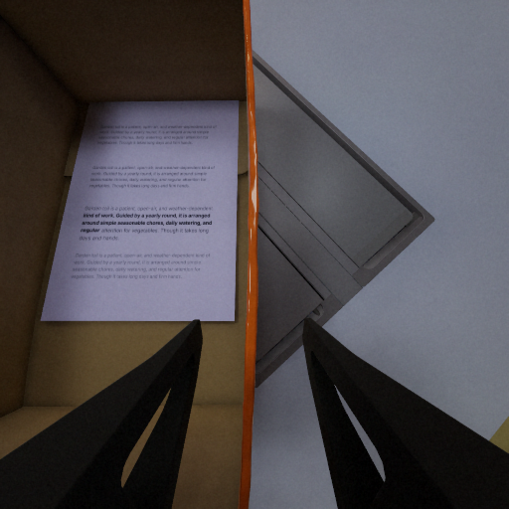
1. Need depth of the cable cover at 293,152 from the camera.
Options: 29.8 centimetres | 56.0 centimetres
29.8 centimetres
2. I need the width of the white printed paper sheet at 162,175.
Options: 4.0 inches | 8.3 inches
8.3 inches
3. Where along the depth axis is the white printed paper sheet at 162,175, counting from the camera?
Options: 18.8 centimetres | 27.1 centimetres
27.1 centimetres
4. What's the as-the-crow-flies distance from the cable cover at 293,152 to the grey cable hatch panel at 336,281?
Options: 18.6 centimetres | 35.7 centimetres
18.6 centimetres
